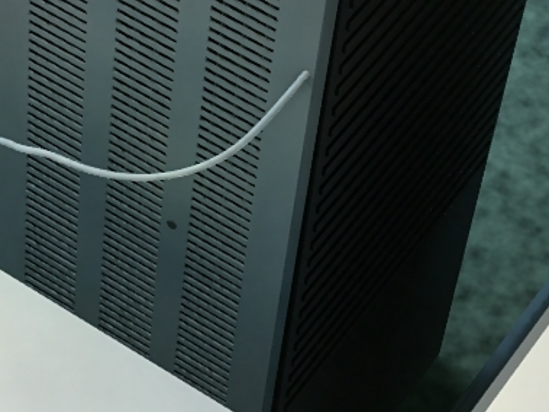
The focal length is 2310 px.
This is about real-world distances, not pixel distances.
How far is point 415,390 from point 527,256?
0.301m

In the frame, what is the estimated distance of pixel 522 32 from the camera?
3647 millimetres

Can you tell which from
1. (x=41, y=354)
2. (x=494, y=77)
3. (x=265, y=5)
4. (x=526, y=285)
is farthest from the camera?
(x=526, y=285)

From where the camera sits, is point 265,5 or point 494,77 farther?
point 494,77

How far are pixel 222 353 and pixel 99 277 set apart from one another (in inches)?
6.38

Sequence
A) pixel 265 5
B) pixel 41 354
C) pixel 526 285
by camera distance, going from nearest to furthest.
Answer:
pixel 265 5, pixel 41 354, pixel 526 285

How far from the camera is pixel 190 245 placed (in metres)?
2.433

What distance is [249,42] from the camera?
2156mm

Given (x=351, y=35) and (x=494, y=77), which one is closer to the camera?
(x=351, y=35)

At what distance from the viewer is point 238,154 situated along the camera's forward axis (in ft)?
7.480

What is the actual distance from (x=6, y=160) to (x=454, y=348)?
36.97 inches

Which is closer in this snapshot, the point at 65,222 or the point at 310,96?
the point at 310,96

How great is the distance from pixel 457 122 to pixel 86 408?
0.642 meters

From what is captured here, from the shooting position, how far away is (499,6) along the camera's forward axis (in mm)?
2569

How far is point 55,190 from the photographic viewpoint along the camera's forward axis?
2515mm

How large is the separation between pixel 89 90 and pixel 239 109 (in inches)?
7.37

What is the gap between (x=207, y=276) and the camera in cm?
247.5

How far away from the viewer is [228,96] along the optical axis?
2.228m

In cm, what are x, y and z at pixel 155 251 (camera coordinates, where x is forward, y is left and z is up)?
(247.8, 12.7, -4.9)

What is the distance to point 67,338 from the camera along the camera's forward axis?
2.289 metres

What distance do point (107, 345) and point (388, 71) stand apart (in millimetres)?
392

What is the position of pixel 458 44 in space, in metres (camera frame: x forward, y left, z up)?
(2.487, -0.197, 0.173)

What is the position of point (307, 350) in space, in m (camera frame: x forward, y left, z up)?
(2.581, -0.037, -0.160)
